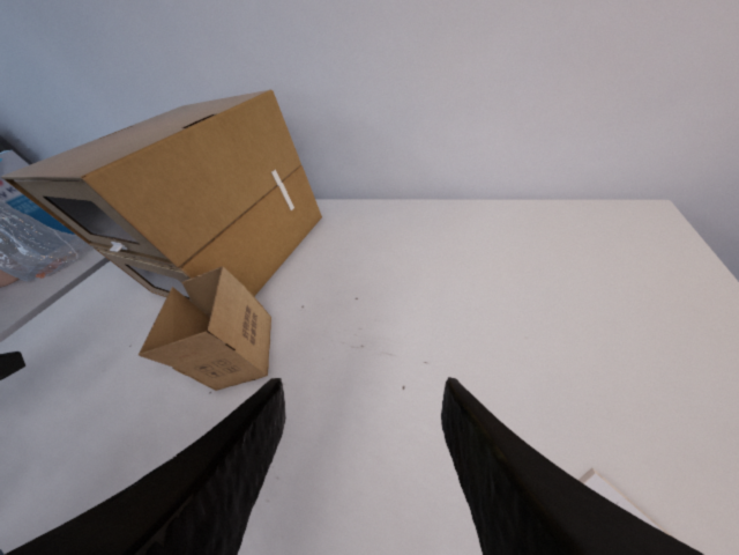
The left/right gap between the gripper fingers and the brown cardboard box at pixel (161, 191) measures 277 millimeters to the left.
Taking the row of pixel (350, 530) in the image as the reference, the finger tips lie above it.
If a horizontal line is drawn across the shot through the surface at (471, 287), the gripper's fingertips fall below it.
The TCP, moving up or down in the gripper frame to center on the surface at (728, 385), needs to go 107 millimeters down.
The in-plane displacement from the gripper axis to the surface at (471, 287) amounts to 176 millimeters to the right and 51 millimeters down.
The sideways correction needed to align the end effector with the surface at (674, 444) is 305 millimeters to the right.
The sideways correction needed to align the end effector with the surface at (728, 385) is 391 millimeters to the right.
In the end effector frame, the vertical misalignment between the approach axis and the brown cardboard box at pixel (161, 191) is 100 millimeters up.
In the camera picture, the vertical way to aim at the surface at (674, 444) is down.
